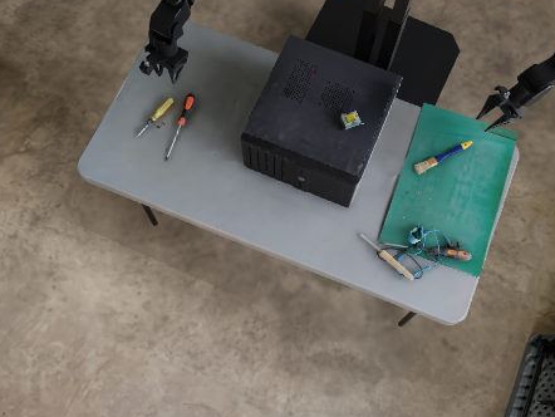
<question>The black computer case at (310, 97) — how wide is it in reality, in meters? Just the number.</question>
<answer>0.35</answer>
